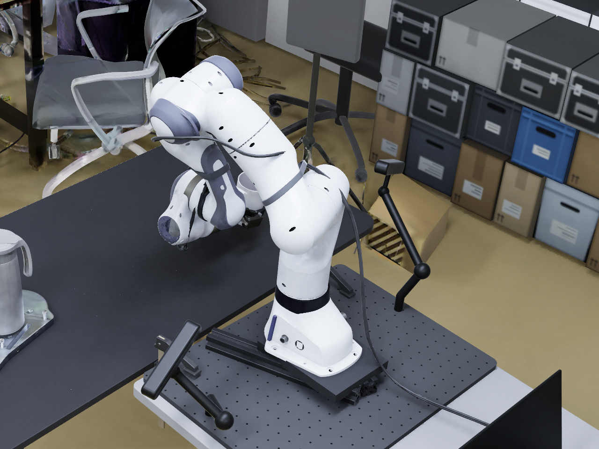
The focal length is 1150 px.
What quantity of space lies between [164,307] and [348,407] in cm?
56.2

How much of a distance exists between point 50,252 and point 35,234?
0.09 meters

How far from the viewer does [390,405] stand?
2.46 m

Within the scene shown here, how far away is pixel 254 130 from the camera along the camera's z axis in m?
2.27

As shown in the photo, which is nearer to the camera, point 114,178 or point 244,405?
point 244,405

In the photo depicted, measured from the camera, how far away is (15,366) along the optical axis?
2534mm

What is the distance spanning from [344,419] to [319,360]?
0.13m

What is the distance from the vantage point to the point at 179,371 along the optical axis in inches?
88.71

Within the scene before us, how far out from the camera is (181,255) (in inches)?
115.64

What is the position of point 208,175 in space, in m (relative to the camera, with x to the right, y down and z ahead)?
(-0.200, -0.109, 2.537)

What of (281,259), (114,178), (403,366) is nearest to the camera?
(281,259)

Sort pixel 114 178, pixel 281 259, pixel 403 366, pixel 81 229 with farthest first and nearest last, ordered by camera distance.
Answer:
pixel 114 178 > pixel 81 229 > pixel 403 366 > pixel 281 259

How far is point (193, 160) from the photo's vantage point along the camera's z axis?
2.52m

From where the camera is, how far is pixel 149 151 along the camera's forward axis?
3.36 metres

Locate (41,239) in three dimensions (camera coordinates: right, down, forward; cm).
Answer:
(-66.0, 3.8, 294.2)

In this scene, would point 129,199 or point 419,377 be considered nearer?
point 419,377

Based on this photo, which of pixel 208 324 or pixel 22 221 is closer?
pixel 208 324

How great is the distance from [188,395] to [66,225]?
2.553 ft

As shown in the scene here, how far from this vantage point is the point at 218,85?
233.8cm

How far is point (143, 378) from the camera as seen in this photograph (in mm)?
2457

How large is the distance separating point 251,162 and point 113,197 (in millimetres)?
949

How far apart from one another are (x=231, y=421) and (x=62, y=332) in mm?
587

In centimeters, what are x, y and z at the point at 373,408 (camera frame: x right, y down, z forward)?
(15.8, 39.2, 244.4)
